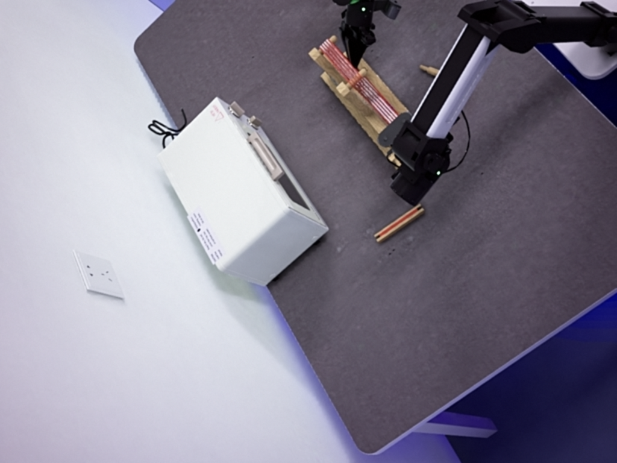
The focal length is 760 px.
The physical length of the white toaster oven at (243, 229) comes to roughly 0.4 m.
Relative to the camera, the white toaster oven at (243, 229) sits at a depth of 1.6 m.
